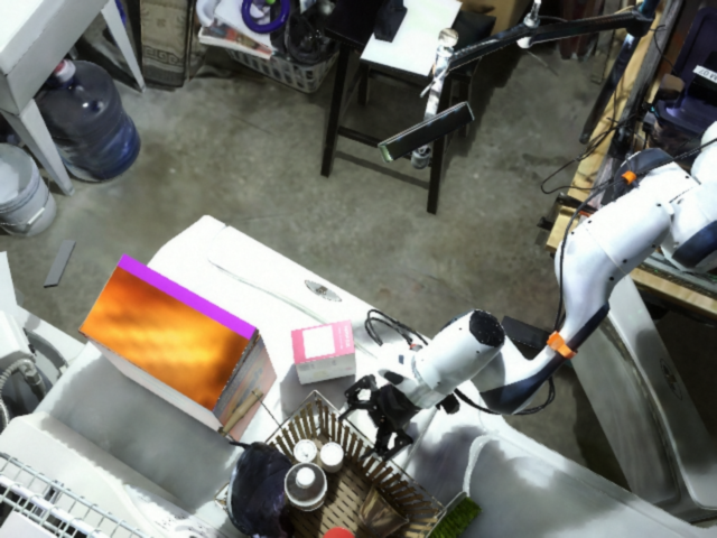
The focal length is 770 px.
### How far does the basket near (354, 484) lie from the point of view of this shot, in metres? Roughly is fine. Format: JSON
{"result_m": 1.4}

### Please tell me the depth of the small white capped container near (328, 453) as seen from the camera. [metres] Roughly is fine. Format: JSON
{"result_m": 1.4}

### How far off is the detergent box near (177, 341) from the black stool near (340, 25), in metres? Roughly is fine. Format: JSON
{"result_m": 1.3}

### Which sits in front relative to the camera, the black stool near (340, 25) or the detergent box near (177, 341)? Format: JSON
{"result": "detergent box"}

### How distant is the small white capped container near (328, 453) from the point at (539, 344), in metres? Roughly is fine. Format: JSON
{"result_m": 1.2}

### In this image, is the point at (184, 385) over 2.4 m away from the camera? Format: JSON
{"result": false}

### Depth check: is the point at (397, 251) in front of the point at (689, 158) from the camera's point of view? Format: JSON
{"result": false}

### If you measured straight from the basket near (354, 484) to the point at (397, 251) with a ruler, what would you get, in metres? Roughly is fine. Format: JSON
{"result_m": 1.3}

